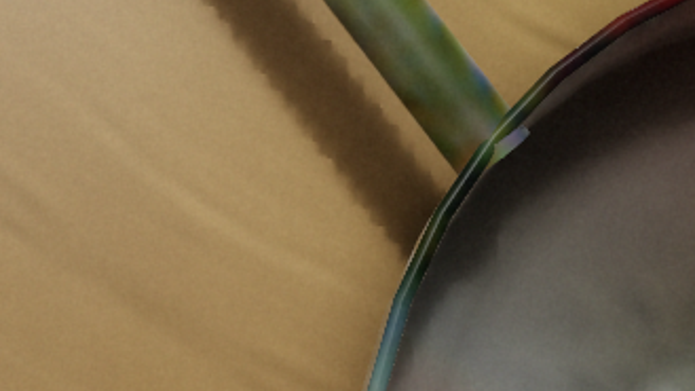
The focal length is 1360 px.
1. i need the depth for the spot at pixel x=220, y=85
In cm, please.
25.5
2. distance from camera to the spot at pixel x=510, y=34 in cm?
26.8
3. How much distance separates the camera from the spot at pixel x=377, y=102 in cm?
26.1
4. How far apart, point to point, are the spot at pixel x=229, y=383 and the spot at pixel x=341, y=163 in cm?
4.6
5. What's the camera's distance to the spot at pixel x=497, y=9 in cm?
26.8
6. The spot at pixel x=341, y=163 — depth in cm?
25.9
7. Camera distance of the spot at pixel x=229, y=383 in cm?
25.1
